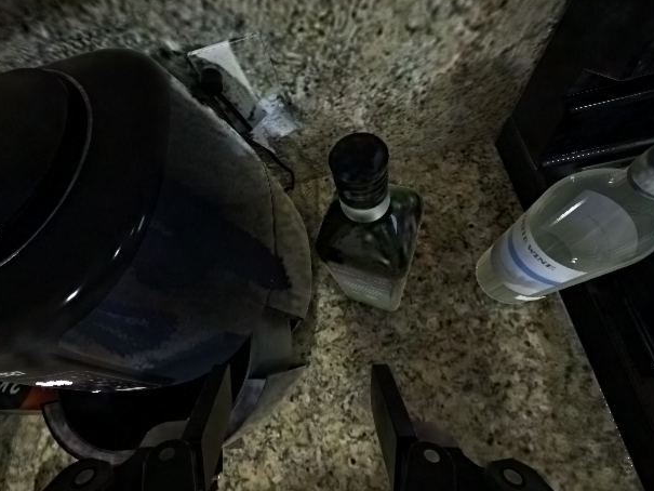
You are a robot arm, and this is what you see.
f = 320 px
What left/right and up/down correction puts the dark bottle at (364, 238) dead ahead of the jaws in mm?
right by 43 millimetres / up by 41 millimetres
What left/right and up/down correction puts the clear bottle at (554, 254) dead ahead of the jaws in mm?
right by 188 millimetres / up by 24 millimetres
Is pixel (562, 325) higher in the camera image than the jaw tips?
yes
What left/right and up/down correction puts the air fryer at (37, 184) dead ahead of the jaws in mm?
left by 138 millimetres / up by 80 millimetres
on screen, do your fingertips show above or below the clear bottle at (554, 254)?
below
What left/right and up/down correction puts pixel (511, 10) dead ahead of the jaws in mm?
right by 194 millimetres / up by 229 millimetres
